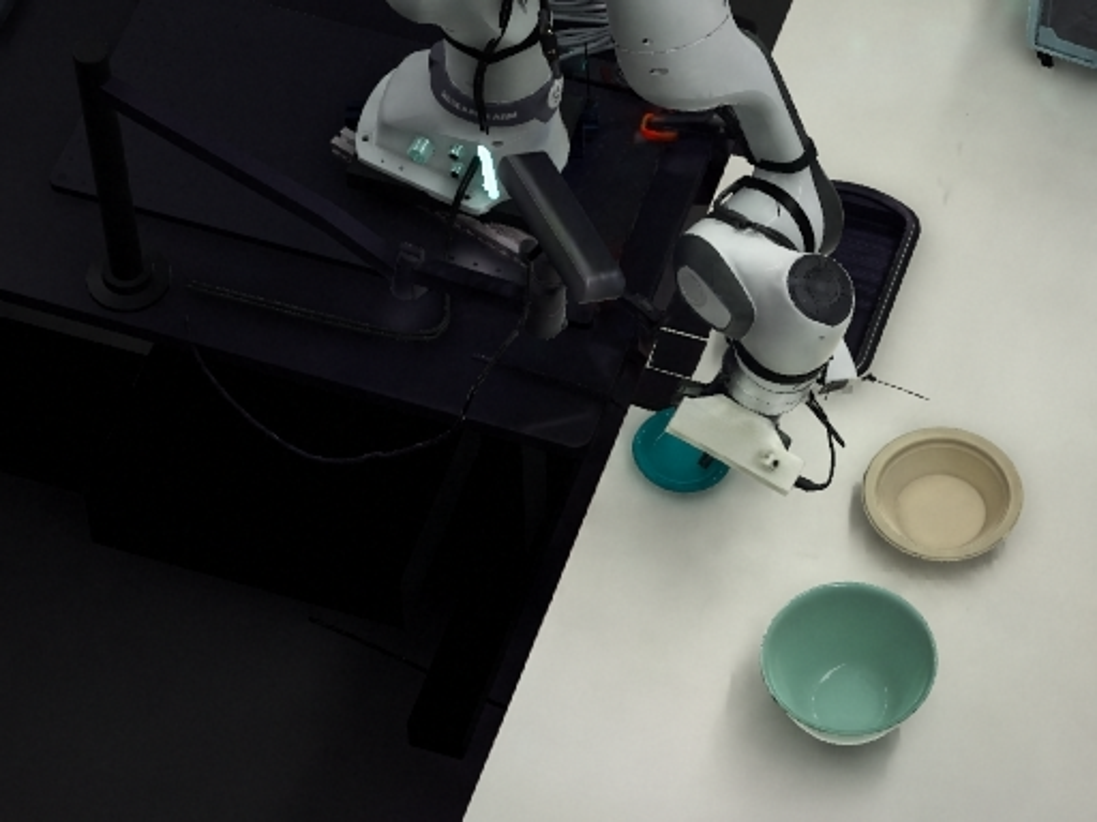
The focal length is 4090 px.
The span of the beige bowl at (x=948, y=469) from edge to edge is 0.16 metres.
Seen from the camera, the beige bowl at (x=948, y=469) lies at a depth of 4.07 metres.
